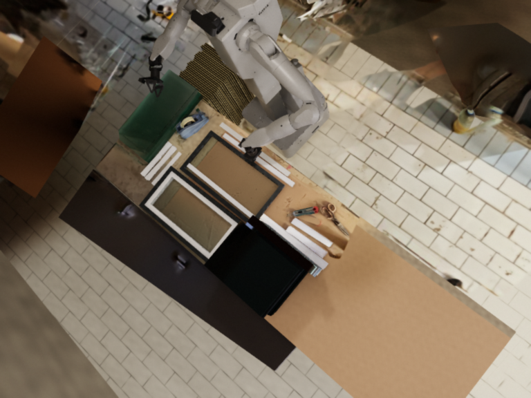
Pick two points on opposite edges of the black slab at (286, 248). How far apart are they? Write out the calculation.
Physical span ≈ 41.0 cm
Opposite edges: (250, 218), (310, 268)
Span in pixels = sqrt((310 - 250)^2 + (268 - 218)^2) = 78 px
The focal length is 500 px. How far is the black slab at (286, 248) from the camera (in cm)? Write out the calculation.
Depth = focal length * physical span / span in pixels = 500 * 41.0 / 78 = 262.8 cm
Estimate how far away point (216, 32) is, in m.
2.536
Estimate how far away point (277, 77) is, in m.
2.580
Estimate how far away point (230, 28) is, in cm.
253.3
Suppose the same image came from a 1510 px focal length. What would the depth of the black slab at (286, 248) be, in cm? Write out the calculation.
Depth = focal length * physical span / span in pixels = 1510 * 41.0 / 78 = 793.7 cm
